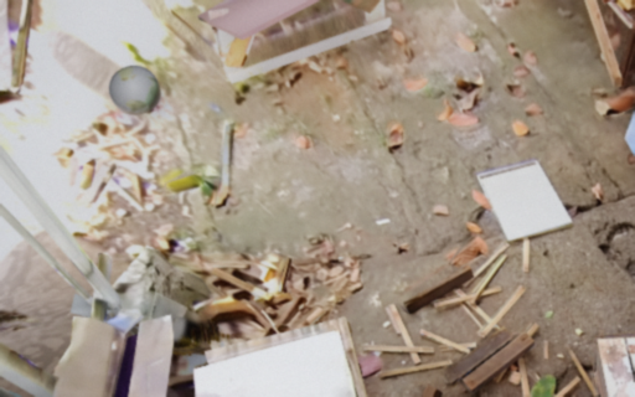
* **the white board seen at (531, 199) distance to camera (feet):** 9.2
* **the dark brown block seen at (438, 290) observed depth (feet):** 8.5
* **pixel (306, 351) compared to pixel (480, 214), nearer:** pixel (306, 351)
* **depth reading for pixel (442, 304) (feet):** 8.5
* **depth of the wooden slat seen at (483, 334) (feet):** 8.2
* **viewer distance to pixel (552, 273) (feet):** 8.5
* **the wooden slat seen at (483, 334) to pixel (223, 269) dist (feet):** 3.8
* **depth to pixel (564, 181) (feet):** 9.3
